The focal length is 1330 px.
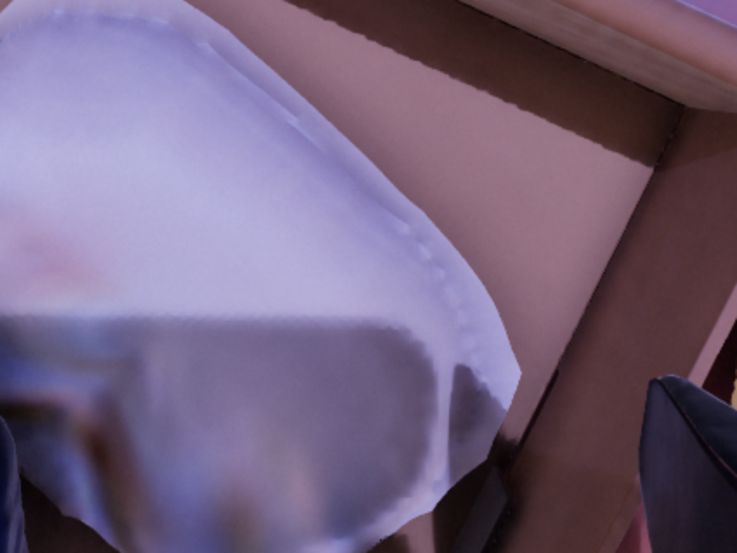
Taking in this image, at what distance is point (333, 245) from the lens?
0.626 feet

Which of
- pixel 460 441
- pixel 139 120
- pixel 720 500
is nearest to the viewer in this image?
pixel 720 500

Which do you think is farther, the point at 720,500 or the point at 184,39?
the point at 184,39

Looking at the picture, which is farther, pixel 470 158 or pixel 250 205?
pixel 470 158

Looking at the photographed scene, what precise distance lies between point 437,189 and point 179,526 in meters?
0.068

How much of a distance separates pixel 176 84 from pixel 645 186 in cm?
8.0

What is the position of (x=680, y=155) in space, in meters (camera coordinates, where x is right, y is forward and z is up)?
(0.049, 0.210, 0.019)

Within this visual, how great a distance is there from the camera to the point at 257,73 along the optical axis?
0.640ft

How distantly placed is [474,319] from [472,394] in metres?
0.012

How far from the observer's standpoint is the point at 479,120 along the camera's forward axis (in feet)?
0.706

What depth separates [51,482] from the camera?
20.6cm

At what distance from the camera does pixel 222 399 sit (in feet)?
0.634

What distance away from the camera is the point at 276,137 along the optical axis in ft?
0.629

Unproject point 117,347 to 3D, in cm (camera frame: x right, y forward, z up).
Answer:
(-3.6, 19.0, -1.0)

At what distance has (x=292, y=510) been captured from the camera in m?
0.201

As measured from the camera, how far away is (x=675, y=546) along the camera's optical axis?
98mm

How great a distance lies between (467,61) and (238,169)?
4.7 centimetres

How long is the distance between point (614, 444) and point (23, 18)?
0.105 m

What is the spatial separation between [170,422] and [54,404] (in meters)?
0.019

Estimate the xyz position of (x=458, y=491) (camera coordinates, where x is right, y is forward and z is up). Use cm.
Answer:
(1.5, 22.5, -3.6)

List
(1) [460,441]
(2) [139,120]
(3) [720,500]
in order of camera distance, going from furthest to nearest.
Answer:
(1) [460,441], (2) [139,120], (3) [720,500]

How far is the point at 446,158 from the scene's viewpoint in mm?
216
